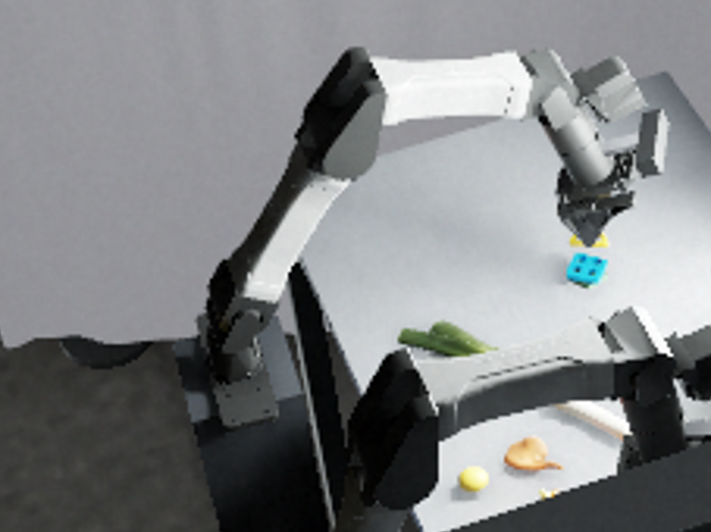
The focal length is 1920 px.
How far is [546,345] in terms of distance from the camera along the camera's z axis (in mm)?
1800

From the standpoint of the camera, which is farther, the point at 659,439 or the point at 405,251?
the point at 405,251

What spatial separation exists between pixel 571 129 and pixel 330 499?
100.5cm

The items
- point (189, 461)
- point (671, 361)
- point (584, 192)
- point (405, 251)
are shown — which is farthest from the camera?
point (189, 461)

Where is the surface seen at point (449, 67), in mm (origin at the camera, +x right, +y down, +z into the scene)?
(107, -226, 2189)

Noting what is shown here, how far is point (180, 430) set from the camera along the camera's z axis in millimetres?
3342

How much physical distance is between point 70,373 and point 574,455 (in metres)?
1.435

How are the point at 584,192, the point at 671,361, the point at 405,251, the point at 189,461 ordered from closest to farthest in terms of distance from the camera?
the point at 671,361, the point at 584,192, the point at 405,251, the point at 189,461

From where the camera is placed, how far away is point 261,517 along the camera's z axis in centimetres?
251.6

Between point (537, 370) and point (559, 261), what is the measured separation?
71.7cm

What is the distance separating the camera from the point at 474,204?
2574 millimetres

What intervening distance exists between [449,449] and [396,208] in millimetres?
428

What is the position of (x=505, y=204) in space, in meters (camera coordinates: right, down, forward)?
(0.202, -0.082, 2.568)

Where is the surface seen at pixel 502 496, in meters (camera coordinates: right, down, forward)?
(0.171, 0.268, 2.224)

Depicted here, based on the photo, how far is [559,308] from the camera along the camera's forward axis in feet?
7.954

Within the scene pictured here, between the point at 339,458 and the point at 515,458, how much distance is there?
2.606 feet

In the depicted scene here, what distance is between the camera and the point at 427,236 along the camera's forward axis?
2541 mm

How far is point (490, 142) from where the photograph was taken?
2.659 m

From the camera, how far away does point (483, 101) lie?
86.68 inches

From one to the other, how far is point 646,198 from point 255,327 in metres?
0.582

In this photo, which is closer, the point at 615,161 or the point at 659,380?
the point at 659,380

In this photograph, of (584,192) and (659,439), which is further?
(584,192)

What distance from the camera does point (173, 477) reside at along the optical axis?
10.727ft
